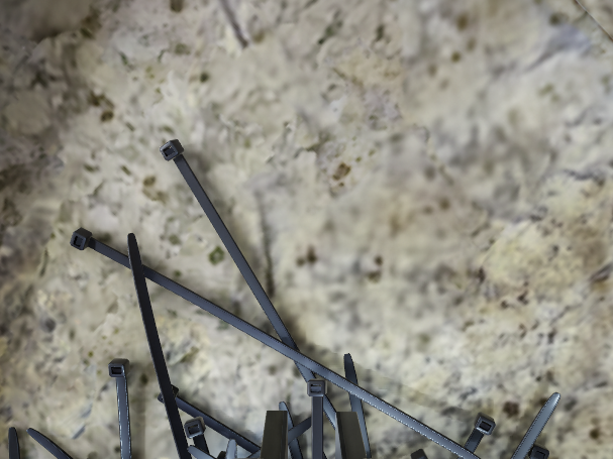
Prompt: Depth reading at the zip tie located at (318,403)?
Response: approx. 23.5 centimeters

Prompt: Report the depth value at the black zip ties located at (138,272).
Response: approx. 23.5 centimeters

Prompt: Report the depth value at point (589,385).
Response: approx. 24.8 centimeters

Prompt: The black zip ties located at (138,272) is how far from the zip tie located at (318,403)?
Response: approx. 8.9 centimeters

Prompt: How far would I have to move to get from point (586,299) to point (154,157) in a straight line?
Response: approx. 18.7 centimeters

Prompt: Give me the depth of point (134,121).
Response: approx. 23.5 centimeters

Prompt: In this picture, how far from the camera is point (40,186)?
Response: approx. 23.8 centimeters

